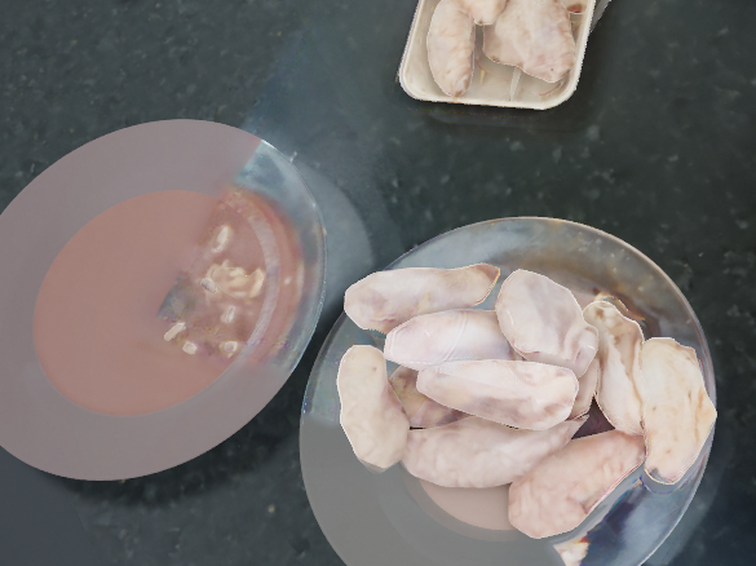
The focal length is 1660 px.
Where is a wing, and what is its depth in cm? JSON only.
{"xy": [677, 429], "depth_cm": 87.2}
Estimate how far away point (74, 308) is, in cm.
101.2
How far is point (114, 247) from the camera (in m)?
1.028
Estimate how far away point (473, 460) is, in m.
0.909
